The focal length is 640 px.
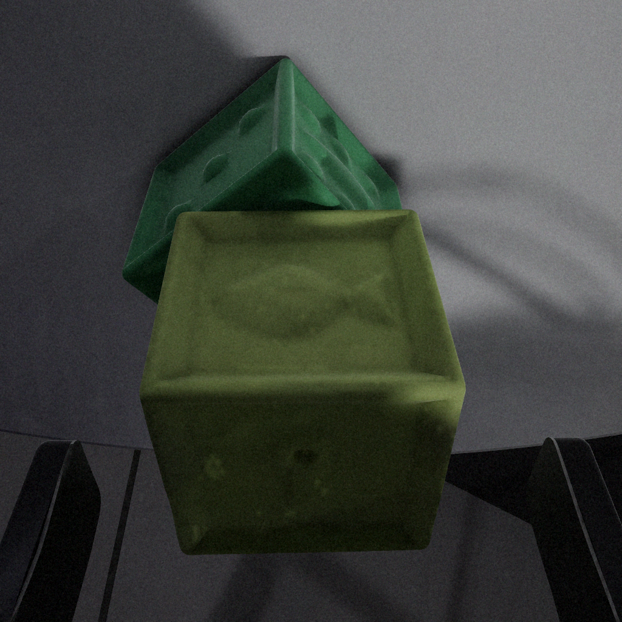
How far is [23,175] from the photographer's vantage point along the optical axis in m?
0.198

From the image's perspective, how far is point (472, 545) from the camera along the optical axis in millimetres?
1521

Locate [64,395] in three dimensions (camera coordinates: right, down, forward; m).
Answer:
(-0.102, 0.035, 0.266)

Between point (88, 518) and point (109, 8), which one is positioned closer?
point (88, 518)

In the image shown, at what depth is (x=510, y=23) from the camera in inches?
6.73

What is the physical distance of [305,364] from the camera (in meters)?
0.112

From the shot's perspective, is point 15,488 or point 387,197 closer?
point 387,197

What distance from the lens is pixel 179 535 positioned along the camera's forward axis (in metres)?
0.133

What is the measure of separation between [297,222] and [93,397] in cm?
16.3

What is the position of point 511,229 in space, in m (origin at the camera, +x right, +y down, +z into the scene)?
(0.067, -0.027, 0.215)

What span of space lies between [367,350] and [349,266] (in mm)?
24

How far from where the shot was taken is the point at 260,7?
0.547 feet

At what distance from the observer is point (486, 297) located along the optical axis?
235mm

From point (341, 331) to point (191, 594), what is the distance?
0.962m

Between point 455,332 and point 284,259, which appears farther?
point 455,332

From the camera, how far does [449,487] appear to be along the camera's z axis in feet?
5.271

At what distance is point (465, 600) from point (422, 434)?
4.702 feet
